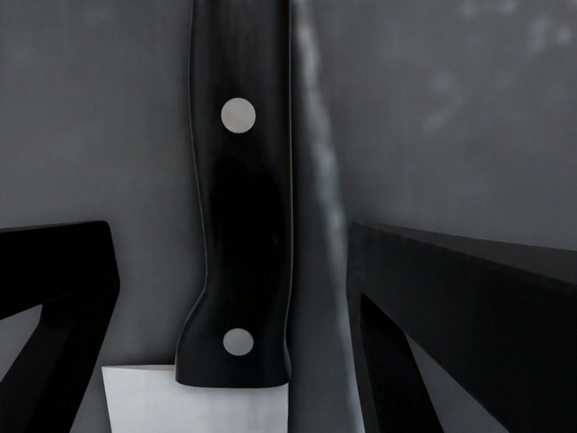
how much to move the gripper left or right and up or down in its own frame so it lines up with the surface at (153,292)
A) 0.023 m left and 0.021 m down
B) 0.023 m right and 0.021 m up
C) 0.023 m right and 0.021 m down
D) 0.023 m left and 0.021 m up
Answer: A
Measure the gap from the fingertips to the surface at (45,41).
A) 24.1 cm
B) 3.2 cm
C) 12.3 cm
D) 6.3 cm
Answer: D
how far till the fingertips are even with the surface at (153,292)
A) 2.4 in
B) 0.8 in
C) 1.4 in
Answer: B
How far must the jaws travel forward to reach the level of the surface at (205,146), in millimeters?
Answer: 12 mm.
